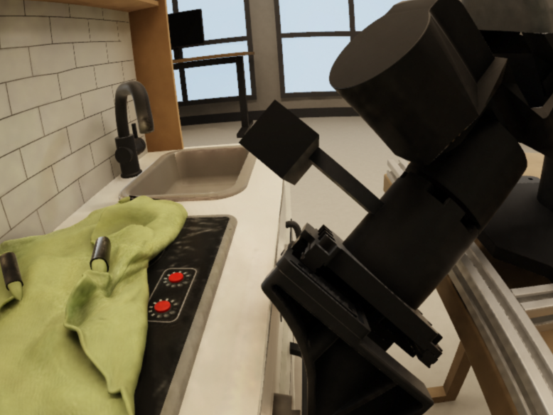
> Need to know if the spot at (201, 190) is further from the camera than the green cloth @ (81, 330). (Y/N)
Y
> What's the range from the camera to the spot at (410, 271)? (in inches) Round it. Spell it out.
Seven inches
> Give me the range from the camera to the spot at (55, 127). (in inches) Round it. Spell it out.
Fifteen inches
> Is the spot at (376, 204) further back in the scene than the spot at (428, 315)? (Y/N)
N
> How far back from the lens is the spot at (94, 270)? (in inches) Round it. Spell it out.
Ten inches
